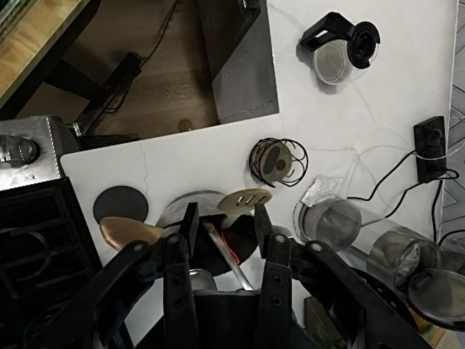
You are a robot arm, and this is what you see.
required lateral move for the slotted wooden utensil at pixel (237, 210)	right
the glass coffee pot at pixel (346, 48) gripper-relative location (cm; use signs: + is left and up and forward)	(-25.4, 18.1, 31.5)
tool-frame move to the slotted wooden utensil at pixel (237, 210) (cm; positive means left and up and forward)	(-1.7, -5.9, 8.5)
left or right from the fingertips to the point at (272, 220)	right
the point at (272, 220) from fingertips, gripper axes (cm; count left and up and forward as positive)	(-13.4, -24.3, 29.8)
